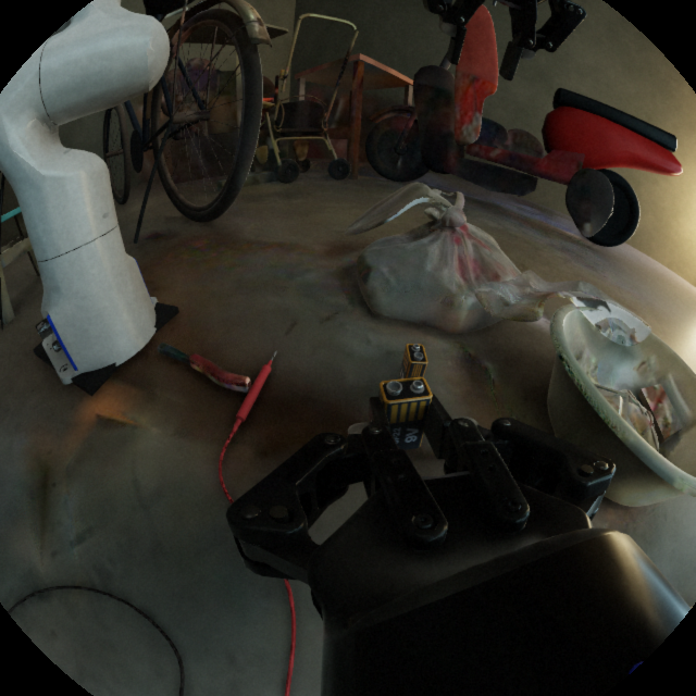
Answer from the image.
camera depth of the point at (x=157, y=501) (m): 0.17
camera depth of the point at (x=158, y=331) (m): 0.33
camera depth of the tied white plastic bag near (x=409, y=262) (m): 0.33
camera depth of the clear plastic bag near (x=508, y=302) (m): 0.28
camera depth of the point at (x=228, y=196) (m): 0.57
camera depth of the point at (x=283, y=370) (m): 0.29
